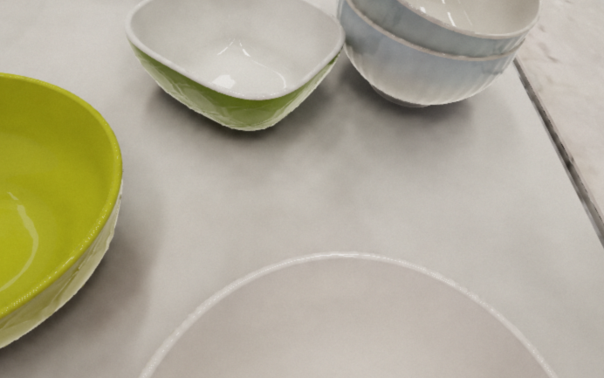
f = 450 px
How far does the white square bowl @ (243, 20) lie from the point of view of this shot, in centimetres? roughly 29.2 centimeters
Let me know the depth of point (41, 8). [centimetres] roughly 30.6 centimeters
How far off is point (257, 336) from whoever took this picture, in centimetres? roughly 14.4 centimeters
